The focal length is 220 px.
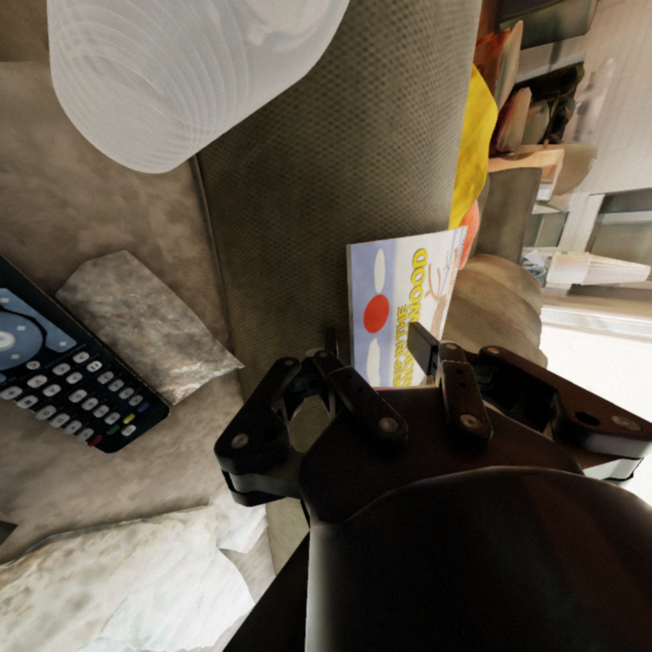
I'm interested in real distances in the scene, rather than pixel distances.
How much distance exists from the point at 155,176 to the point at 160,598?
37.3 centimetres

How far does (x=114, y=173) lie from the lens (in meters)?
0.145

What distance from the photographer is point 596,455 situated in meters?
0.070

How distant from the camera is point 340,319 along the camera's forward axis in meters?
0.166

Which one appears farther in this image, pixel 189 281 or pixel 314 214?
pixel 189 281

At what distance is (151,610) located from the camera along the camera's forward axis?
20.6 centimetres

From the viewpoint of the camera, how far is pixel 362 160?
133mm

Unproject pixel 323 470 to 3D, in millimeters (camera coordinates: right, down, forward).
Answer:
(-1, 42, 64)

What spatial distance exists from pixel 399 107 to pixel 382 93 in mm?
13

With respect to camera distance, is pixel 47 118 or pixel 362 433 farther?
pixel 47 118

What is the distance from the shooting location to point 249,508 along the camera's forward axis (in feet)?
0.943

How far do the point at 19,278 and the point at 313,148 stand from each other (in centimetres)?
16.8

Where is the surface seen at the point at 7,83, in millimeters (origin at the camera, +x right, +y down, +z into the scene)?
(-160, -122, 112)

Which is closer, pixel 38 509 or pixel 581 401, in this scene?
pixel 581 401

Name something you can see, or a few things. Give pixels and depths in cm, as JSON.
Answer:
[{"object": "remote control", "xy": [38, 363], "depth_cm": 11.9}, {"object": "crinkled plastic packaging", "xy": [159, 318], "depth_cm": 15.9}]

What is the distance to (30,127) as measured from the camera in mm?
119

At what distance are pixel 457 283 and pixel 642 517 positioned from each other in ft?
3.625

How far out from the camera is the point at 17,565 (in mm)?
145
